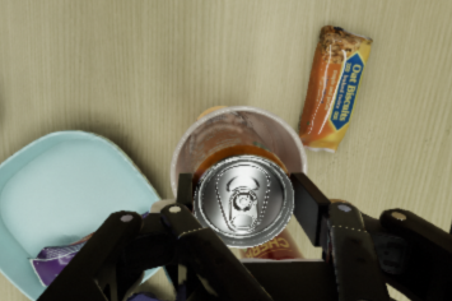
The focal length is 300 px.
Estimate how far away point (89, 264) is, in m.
0.087
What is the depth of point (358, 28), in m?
0.293
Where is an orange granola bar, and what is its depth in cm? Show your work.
Location: (327, 91)
Edges: (315, 151), (347, 31)
Apparent span = sqrt((347 - 315)^2 + (151 - 31)^2) = 124 px
Physical span ≈ 12.0 cm
Distance from the camera = focal length * physical span / apparent span = 300 * 12.0 / 124 = 29.0 cm
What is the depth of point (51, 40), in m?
0.290
